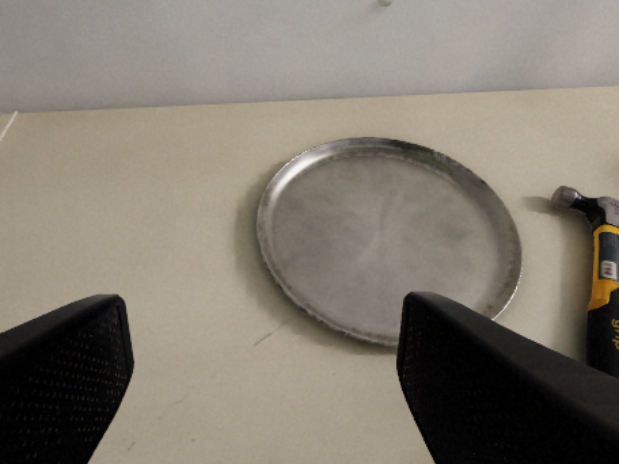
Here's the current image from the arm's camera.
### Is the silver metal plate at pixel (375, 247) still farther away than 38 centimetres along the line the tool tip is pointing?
No

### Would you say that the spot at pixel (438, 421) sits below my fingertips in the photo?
Yes

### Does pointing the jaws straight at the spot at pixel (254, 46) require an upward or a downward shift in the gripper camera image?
up

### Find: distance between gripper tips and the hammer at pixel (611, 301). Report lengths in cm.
35.6

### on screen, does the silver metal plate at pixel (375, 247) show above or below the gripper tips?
Above

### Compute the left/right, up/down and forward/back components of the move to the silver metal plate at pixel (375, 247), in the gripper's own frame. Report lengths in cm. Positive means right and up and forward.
(9.8, -7.2, 26.5)

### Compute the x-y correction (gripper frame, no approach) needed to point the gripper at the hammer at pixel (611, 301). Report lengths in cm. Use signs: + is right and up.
(28.2, -9.6)

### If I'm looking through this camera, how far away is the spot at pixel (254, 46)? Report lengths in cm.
44.6

